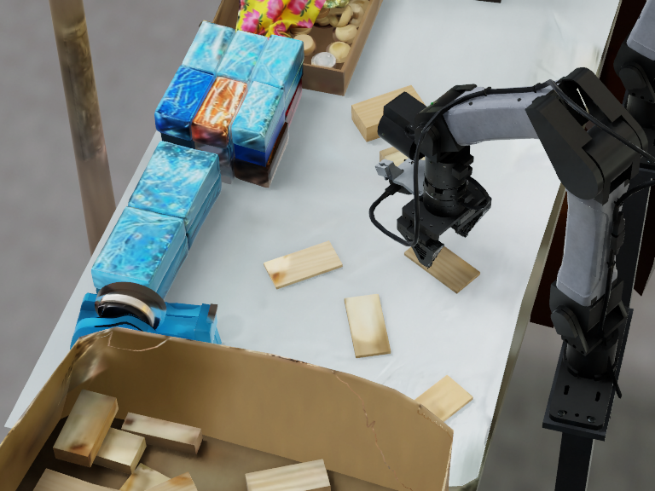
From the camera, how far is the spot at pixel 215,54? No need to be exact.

Approximately 2.5 meters

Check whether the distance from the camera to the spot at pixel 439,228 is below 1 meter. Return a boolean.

False

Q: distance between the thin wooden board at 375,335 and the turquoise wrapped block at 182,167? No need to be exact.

Approximately 0.4 meters

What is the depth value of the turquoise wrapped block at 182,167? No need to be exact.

Approximately 2.4 meters

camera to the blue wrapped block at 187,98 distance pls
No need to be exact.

Approximately 2.5 meters

